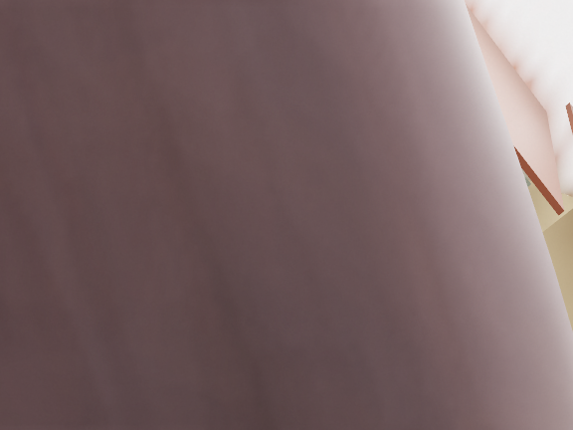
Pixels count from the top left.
The real-world distance between the point at (471, 290) and the point at (420, 251) is approximately 0.6 centimeters.
The point at (194, 44) lies at a distance from the point at (167, 405) of about 1.8 centimeters.
The z-distance from the camera to the point at (330, 17) is 3.3 centimeters.
The camera depth at the point at (59, 315) is 2.8 centimeters.
The estimated depth of the point at (420, 251) from the camera is 3.6 centimeters.
